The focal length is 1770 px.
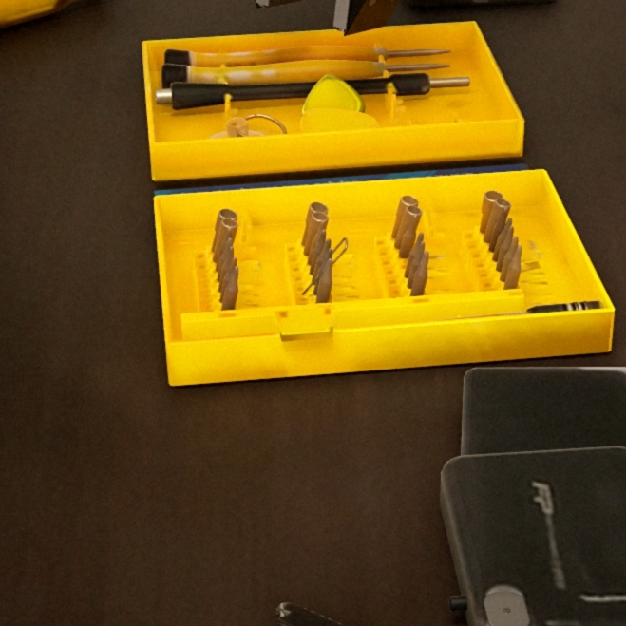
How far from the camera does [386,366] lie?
57.3 cm

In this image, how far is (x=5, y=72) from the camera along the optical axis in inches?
30.71

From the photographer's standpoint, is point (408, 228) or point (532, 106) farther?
point (532, 106)

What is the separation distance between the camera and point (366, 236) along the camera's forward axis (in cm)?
64.5

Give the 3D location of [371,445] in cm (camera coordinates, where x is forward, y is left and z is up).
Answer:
(54.1, -1.8, -4.1)

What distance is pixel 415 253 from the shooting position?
0.595 metres

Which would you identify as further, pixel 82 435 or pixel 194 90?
pixel 194 90

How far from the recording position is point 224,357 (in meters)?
0.564

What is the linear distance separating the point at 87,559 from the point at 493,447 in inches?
4.75

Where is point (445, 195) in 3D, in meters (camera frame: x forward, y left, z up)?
(0.656, -0.049, 0.044)

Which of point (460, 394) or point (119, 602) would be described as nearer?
point (119, 602)

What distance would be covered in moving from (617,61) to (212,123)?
18.7 cm

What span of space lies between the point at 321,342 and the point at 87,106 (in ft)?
0.752

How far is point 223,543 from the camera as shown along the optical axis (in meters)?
0.502

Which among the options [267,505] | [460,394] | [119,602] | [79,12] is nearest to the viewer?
[119,602]

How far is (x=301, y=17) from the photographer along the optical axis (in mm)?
829

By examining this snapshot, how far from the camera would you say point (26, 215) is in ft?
2.194

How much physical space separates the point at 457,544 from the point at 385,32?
0.350 metres

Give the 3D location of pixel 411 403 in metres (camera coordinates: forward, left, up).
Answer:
(0.560, -0.031, -0.029)

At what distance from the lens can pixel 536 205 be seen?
0.662m

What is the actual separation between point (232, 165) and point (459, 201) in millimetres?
92

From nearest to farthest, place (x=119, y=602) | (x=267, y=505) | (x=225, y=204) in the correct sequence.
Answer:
(x=119, y=602) < (x=267, y=505) < (x=225, y=204)

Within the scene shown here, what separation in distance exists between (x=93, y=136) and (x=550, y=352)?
0.782ft
